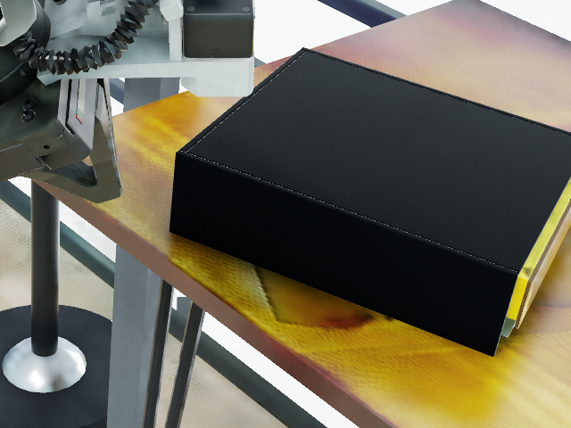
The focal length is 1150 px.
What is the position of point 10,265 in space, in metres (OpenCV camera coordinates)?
(-0.469, 0.087, 1.960)

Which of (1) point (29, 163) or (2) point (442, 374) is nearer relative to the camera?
(1) point (29, 163)

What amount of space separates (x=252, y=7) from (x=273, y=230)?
0.33 metres

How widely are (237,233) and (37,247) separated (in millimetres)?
844

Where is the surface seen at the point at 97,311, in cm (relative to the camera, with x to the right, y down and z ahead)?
(-30.8, 16.0, 188.6)

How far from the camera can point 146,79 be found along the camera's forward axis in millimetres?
1174

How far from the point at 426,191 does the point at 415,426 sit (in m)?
0.17

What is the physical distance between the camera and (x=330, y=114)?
2.812ft

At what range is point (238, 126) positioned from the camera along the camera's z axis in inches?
32.50

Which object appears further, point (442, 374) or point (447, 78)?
point (447, 78)

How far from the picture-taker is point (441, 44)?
3.773 ft

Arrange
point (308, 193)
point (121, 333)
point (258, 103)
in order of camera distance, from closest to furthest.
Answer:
1. point (308, 193)
2. point (258, 103)
3. point (121, 333)

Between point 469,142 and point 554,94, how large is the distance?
10.71 inches

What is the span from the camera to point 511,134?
2.843ft

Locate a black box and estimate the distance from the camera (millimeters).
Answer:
[491,181], 804 millimeters

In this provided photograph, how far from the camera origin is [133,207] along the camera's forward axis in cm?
84.3

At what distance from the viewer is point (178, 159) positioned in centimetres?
78.6

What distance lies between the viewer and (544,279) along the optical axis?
0.83 m
